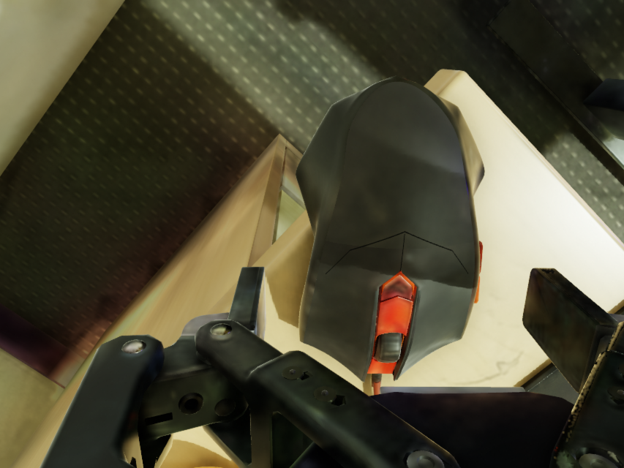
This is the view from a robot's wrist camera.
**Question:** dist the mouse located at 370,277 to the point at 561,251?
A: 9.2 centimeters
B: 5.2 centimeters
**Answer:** A

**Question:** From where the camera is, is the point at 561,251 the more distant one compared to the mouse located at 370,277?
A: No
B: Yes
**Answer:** B

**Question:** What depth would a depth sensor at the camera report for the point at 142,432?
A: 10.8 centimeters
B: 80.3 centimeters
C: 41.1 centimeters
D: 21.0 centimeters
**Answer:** A

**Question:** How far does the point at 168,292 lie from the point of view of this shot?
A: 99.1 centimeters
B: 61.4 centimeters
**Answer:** B

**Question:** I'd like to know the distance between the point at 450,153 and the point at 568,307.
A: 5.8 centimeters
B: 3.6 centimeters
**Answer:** A

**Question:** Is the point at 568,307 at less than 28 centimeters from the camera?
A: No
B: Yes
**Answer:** B

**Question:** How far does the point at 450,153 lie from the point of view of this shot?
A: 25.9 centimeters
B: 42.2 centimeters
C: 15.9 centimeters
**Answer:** C

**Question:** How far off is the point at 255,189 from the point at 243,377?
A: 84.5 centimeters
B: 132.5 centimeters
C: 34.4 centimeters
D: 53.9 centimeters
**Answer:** D

